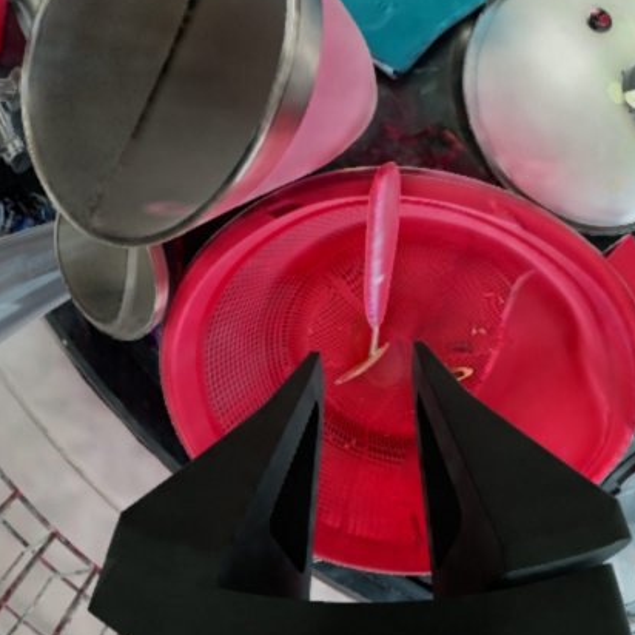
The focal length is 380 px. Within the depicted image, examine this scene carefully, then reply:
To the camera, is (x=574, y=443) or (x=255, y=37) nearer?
(x=255, y=37)

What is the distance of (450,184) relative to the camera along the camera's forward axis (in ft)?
0.38

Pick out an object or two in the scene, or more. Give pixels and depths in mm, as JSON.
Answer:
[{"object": "pink tumbler", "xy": [187, 60], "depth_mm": 126}, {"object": "red handled spoon", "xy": [383, 188], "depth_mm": 112}, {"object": "silver pressure cooker lid", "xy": [538, 111], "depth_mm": 151}]

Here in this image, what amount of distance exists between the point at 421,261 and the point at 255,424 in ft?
0.58

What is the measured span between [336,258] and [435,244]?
2.46 inches

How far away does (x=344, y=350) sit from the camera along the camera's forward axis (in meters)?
0.27

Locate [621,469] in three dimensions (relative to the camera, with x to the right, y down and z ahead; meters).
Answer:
(0.255, 0.143, 0.235)

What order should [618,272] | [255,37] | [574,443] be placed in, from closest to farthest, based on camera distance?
[618,272] → [255,37] → [574,443]

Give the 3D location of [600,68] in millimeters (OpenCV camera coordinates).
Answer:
(143, -126, 123)

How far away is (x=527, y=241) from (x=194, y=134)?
0.477ft

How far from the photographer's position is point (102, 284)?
0.663 ft

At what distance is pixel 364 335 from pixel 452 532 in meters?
0.18

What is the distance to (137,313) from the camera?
7.92 inches

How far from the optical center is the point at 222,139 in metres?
0.15

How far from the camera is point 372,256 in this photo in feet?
0.46

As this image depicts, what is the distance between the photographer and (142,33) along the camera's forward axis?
0.323 feet

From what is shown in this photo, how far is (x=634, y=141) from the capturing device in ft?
0.44

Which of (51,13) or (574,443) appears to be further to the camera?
(574,443)
